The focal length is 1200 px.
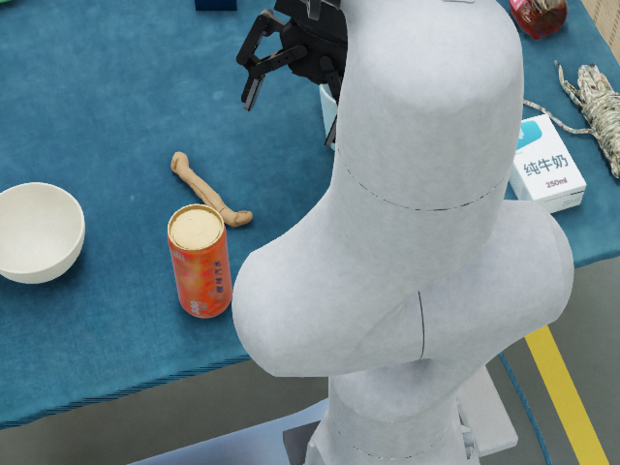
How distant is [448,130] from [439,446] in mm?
466

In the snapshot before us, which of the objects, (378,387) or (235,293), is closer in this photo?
(235,293)

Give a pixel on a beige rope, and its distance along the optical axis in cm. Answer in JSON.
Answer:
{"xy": [607, 106], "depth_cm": 139.4}

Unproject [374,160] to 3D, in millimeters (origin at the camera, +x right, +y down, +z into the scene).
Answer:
(37, -41, 683)

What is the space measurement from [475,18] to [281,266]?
26.5 centimetres

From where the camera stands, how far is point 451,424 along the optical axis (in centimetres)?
105.8

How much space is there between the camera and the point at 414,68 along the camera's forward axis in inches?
24.85

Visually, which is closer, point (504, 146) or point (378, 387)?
point (504, 146)

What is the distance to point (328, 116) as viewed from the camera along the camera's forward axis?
1354 mm

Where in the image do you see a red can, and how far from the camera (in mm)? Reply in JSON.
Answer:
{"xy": [209, 247], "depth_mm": 1180}

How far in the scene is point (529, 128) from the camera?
1.375 meters

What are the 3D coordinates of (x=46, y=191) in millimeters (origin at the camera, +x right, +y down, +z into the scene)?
(-291, -45, 1320)

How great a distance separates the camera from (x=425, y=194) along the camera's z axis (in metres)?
0.688

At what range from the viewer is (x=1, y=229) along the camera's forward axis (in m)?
1.322

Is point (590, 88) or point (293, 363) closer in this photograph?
point (293, 363)

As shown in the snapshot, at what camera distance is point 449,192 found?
688 mm

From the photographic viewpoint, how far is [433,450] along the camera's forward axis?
1041 millimetres

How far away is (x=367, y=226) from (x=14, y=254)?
689mm

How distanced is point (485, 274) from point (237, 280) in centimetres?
17.9
